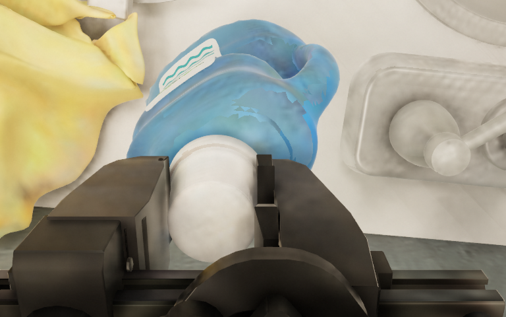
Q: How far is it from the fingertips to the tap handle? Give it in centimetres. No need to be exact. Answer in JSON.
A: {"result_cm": 12}
